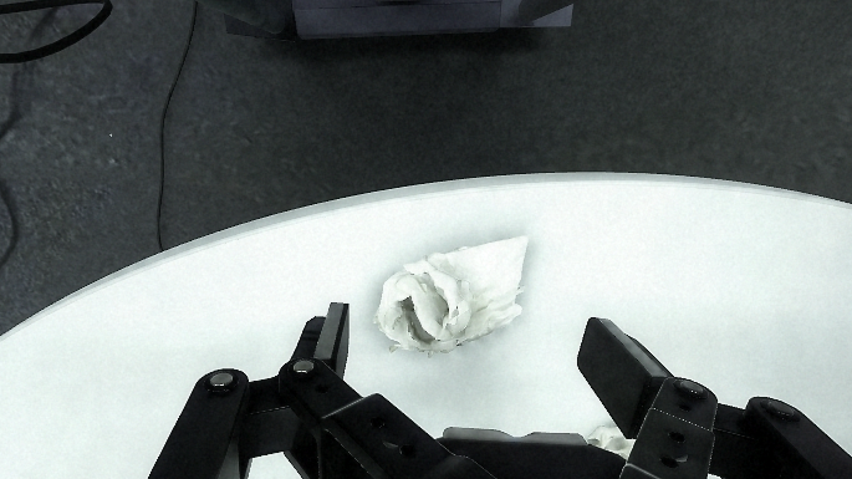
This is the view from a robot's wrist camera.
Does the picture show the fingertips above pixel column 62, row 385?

Yes.

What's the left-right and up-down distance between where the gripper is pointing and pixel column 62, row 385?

Slide 20.2 cm left and 6.3 cm down.

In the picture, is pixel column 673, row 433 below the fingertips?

Yes.

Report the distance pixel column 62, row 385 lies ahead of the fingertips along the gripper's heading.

Estimated 4.2 cm.

